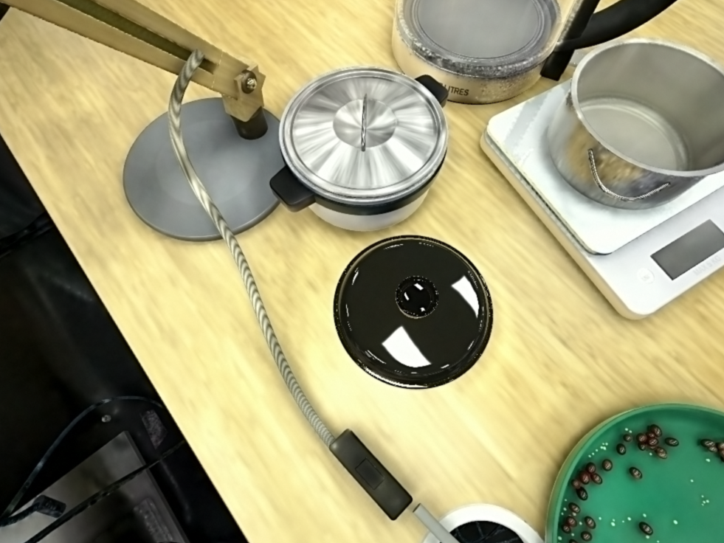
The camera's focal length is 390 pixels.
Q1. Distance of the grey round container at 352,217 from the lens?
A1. 294 mm

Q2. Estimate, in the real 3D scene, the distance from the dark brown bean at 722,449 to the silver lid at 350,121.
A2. 333 mm

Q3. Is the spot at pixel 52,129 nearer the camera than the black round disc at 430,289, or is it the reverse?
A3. The black round disc at 430,289

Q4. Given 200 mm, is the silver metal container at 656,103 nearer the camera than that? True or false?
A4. False

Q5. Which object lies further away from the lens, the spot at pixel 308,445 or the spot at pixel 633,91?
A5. The spot at pixel 633,91

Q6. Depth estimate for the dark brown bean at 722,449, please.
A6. 255 mm

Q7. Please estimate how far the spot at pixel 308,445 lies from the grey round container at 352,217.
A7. 163 mm

